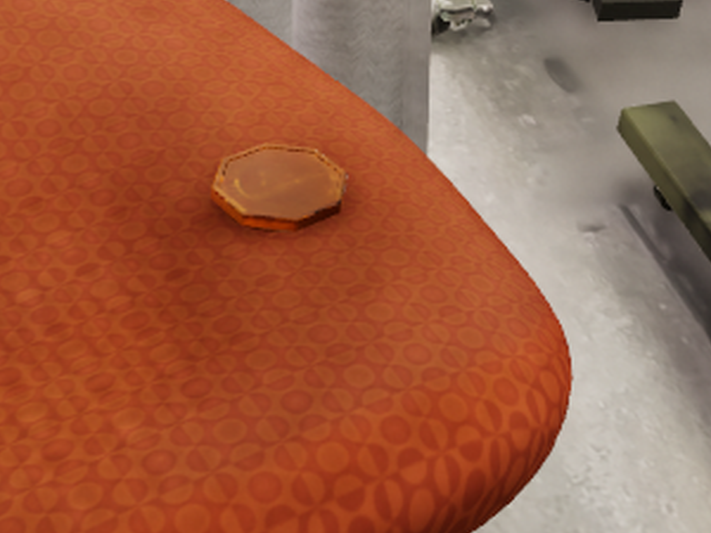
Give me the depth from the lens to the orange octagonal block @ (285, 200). roughly 26.8 inches
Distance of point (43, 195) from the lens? roughly 27.6 inches
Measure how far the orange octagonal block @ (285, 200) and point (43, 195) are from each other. roughly 4.8 inches
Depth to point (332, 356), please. roughly 23.5 inches
